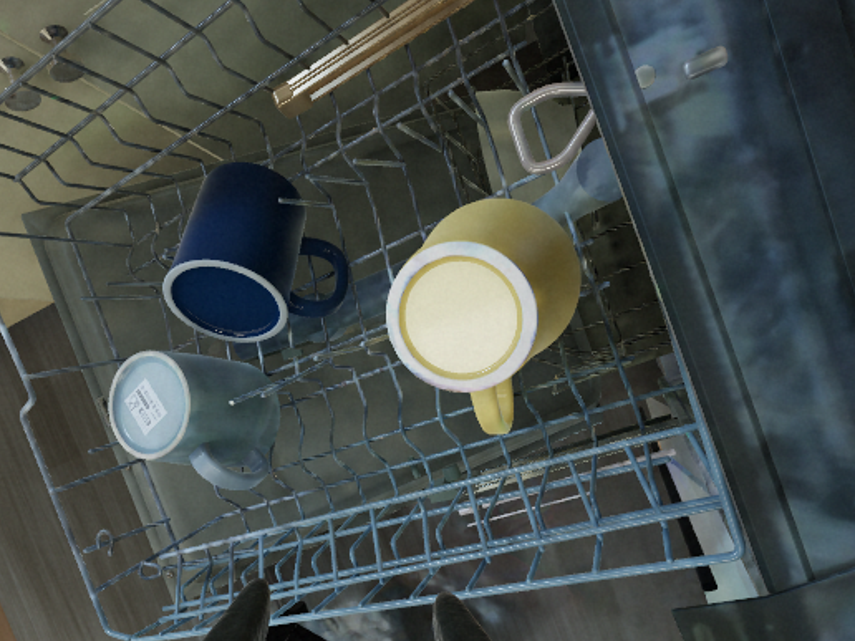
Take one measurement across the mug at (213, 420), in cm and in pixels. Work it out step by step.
Real span ≈ 12.1 cm
Edge pixels: (109, 398), (276, 434)
Apparent span = √((276 - 109)² + (434 - 398)²) = 171 px
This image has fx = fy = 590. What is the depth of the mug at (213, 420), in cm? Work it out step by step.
Depth = focal length · real span / apparent span = 590 · 12.1 / 171 = 41.7 cm
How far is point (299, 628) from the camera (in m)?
1.079
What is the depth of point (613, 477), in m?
0.996
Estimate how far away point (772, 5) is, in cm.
15.2
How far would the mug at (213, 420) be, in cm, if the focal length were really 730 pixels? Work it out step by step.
Depth = focal length · real span / apparent span = 730 · 12.1 / 171 = 51.7 cm
